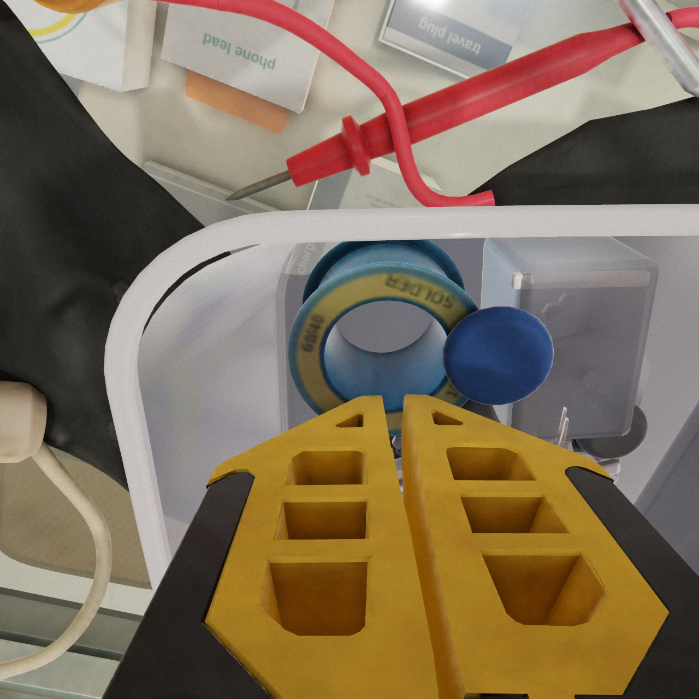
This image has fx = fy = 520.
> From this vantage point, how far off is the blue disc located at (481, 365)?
9.9 centimeters.
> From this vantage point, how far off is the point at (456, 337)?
9.9 centimeters.
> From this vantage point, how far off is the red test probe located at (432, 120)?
10.5 centimeters.
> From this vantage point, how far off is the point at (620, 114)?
11.0 centimeters.
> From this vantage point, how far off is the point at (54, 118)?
10.4 centimeters.
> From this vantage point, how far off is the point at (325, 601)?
6.2 centimeters.
